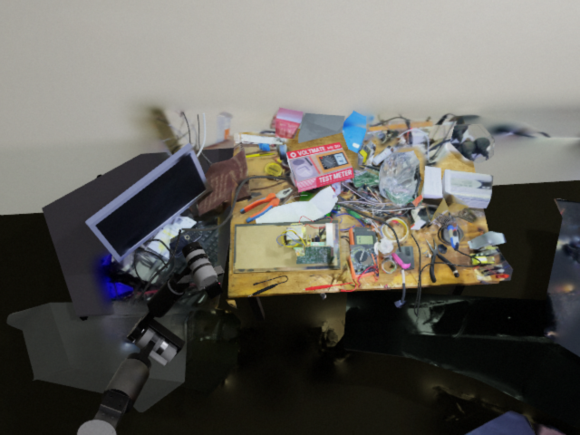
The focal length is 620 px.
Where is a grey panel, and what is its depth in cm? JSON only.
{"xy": [315, 128], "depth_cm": 224.0}
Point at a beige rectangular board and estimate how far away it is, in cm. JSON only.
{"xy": [314, 242], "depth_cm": 199.2}
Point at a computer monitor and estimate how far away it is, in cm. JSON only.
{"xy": [178, 182], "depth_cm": 212.2}
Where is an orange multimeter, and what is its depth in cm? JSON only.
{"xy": [359, 236], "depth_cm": 209.9}
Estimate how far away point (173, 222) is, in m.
2.303
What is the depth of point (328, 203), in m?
2.181
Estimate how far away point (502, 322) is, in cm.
222.8
